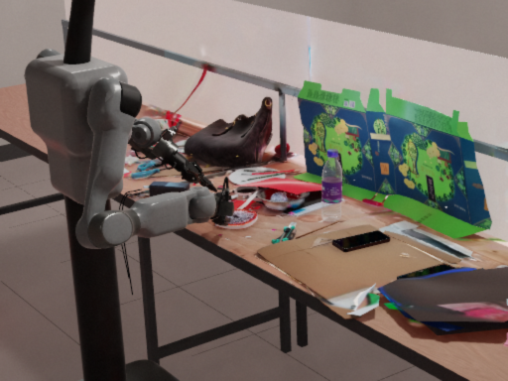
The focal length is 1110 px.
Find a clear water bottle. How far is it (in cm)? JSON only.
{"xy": [333, 186], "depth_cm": 342.5}
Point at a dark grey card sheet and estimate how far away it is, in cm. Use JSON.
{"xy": [461, 289], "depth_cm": 288.6}
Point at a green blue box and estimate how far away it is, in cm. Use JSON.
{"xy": [433, 171], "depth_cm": 337.1}
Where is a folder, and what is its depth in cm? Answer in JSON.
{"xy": [445, 273], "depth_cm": 301.7}
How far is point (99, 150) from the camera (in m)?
2.851
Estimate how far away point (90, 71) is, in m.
2.954
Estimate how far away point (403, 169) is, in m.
3.522
